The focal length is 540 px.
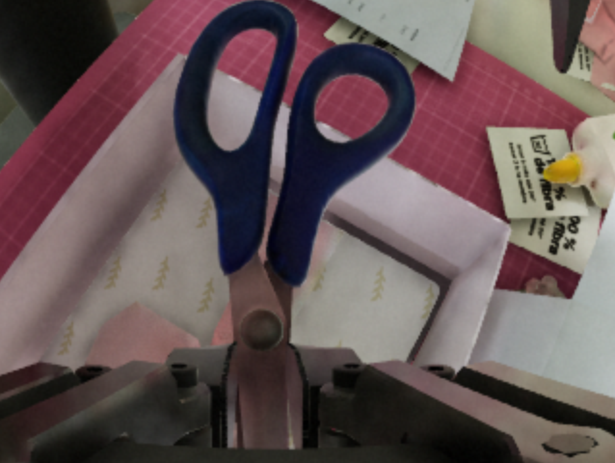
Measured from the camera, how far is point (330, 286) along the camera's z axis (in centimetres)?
25.1

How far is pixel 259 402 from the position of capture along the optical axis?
13.8cm

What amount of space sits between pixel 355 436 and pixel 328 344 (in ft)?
0.555

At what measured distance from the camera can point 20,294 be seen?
0.203m

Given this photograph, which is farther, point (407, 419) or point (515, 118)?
point (515, 118)

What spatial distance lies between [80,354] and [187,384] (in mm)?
177

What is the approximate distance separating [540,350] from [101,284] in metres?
0.206

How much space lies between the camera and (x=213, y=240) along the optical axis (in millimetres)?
253

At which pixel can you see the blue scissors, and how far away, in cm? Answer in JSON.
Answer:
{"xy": [257, 323], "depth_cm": 14.2}

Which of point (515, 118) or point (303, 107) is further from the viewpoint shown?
point (515, 118)

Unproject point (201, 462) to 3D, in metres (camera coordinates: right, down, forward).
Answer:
(-0.011, 0.025, 0.054)

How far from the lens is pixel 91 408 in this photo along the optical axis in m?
0.052

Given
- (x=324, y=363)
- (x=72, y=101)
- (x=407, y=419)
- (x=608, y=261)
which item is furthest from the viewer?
(x=72, y=101)

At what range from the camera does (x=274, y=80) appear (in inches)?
6.48

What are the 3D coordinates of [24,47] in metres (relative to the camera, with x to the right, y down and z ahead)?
(-0.224, -0.143, 0.364)

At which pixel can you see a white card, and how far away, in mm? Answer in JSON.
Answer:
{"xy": [531, 197], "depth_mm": 298}

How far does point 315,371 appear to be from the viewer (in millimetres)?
98

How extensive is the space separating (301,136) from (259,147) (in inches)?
0.53

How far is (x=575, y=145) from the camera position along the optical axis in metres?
0.311
